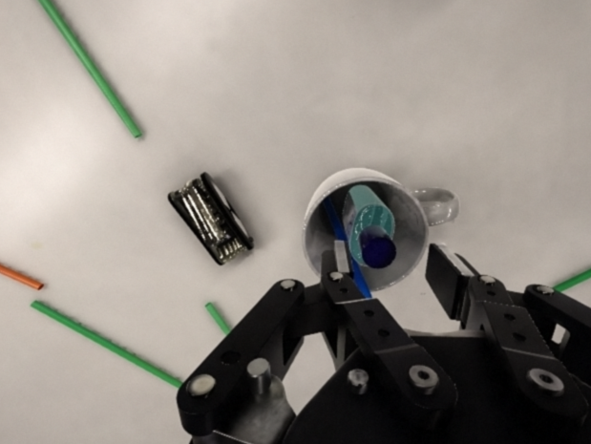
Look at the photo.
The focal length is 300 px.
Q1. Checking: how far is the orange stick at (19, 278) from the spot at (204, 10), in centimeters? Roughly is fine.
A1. Roughly 34 centimetres.

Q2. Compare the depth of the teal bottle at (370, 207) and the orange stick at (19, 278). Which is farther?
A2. The orange stick.

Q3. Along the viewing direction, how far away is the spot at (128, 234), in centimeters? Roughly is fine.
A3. Roughly 34 centimetres.

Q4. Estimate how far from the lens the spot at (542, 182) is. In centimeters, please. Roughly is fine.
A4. Roughly 29 centimetres.

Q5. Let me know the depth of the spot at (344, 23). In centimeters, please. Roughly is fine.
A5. Roughly 27 centimetres.

